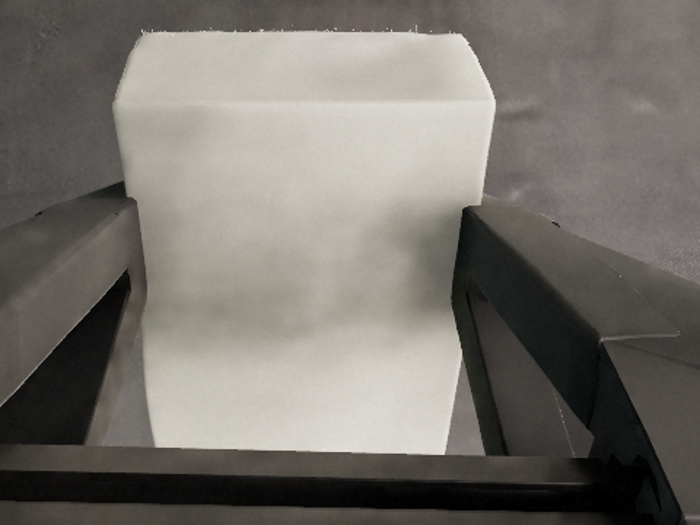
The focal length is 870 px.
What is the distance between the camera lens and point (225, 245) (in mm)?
142

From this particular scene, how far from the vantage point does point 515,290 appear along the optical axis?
113 millimetres

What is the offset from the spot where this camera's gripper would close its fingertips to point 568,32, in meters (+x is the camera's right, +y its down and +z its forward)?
(0.093, -0.080, 0.179)

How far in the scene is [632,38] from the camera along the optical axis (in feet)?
1.112

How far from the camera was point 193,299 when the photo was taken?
14.8 centimetres

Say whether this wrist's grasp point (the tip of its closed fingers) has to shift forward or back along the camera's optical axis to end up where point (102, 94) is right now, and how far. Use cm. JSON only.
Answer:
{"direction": "forward", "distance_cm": 16.7}

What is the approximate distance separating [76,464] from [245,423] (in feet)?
0.270

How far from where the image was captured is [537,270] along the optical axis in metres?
0.107

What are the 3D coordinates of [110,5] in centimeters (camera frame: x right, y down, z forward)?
(-9.5, -10.2, 33.9)

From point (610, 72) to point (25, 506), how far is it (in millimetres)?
300

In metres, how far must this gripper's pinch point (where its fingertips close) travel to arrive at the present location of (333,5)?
0.204

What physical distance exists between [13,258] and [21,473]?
29 mm

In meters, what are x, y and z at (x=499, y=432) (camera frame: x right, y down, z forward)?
(0.021, 0.024, 0.124)

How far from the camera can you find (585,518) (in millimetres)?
84

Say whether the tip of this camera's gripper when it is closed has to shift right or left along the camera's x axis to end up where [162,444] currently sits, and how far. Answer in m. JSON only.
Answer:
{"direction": "left", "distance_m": 0.028}

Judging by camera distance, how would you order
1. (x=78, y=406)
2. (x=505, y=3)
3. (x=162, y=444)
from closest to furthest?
(x=78, y=406) < (x=162, y=444) < (x=505, y=3)

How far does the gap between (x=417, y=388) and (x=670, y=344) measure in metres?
0.080

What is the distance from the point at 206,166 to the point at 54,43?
9.13 inches

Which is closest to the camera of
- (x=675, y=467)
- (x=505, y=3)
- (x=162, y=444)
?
(x=675, y=467)

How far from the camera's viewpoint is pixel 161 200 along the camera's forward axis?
13.6cm

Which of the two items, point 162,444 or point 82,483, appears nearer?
point 82,483

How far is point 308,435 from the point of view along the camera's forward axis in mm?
170

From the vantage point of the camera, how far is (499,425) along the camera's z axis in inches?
4.89

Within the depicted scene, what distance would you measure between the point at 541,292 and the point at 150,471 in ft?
0.161

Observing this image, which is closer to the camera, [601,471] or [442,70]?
[601,471]

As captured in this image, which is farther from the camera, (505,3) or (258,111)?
(505,3)

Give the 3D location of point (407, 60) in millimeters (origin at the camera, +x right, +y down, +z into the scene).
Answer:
(9, -33, 141)
